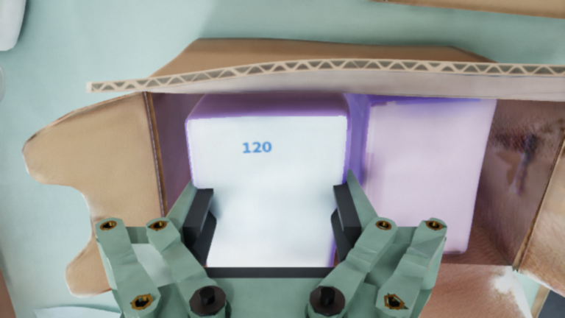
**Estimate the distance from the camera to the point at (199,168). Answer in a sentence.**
The distance from the camera to the point at (199,168) is 16.8 cm.

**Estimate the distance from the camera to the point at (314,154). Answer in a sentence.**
The distance from the camera to the point at (314,154) is 16.8 cm.

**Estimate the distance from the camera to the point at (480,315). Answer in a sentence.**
The distance from the camera to the point at (480,315) is 19.7 cm.

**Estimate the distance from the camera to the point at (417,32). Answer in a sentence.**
The distance from the camera to the point at (417,32) is 28.9 cm.

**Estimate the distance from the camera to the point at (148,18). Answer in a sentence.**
The distance from the camera to the point at (148,18) is 28.6 cm.

